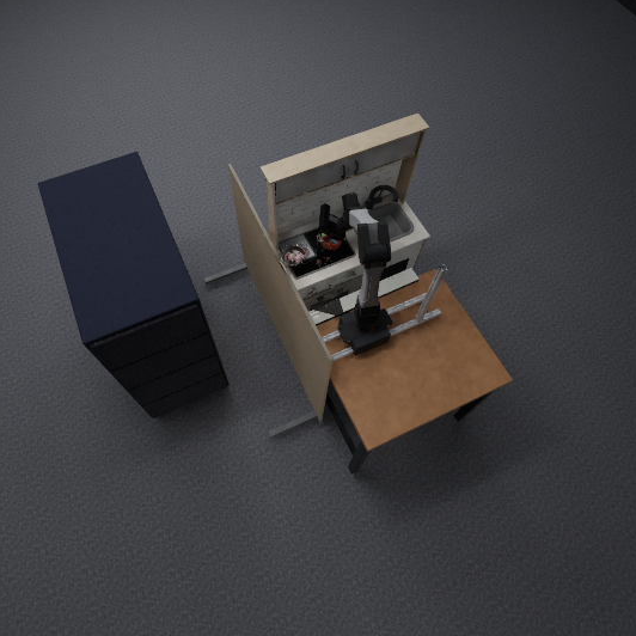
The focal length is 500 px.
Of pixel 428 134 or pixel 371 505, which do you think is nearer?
pixel 371 505

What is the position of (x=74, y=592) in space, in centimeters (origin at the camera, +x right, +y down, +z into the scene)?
(-97.4, 109.5, 201.0)

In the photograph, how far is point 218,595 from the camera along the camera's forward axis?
2031 millimetres

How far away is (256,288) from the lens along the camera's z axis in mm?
2658

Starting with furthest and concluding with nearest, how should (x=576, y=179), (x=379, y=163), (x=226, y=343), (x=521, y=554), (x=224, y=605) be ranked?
(x=576, y=179) > (x=226, y=343) > (x=521, y=554) > (x=224, y=605) > (x=379, y=163)

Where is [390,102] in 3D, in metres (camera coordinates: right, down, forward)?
(0.479, -1.437, 3.327)

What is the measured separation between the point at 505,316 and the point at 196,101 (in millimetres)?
2363

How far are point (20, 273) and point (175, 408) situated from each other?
1210 mm

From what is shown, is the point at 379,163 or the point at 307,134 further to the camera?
the point at 307,134

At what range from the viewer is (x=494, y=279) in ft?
8.999

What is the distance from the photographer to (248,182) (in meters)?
2.979

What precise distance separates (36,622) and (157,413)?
89.6 cm

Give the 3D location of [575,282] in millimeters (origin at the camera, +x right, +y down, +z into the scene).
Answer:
(1374, -192, 2753)

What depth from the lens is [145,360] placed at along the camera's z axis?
176.9 cm

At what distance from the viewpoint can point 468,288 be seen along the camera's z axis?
8.891 feet

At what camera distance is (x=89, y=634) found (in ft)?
6.405

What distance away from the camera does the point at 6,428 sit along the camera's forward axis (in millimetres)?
2279

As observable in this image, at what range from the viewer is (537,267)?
2.788m

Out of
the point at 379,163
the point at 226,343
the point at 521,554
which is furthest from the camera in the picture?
the point at 226,343

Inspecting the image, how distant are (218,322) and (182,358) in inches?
27.16

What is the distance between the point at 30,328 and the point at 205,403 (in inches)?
39.45

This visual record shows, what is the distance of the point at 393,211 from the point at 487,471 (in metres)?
1.222

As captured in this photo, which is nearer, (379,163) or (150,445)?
(379,163)
